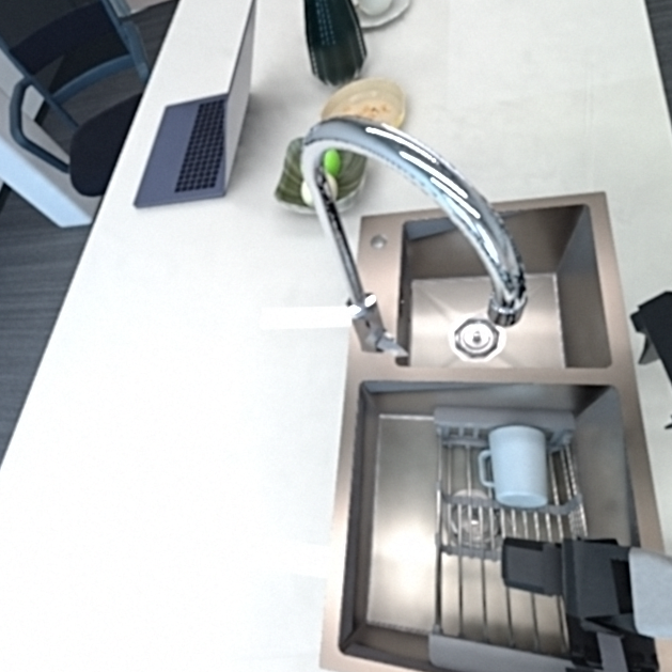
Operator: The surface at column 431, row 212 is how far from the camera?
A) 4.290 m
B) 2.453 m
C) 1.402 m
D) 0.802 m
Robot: D
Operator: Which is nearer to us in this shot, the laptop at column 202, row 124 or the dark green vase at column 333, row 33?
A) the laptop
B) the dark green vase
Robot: B
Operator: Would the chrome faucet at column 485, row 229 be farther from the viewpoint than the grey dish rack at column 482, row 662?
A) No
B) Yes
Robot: A
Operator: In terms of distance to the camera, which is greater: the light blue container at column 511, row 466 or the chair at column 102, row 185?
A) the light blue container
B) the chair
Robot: B
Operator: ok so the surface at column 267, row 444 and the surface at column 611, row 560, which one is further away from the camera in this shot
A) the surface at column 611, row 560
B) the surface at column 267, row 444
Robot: B
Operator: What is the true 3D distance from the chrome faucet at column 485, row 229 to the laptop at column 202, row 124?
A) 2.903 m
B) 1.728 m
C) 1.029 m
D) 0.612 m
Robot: C
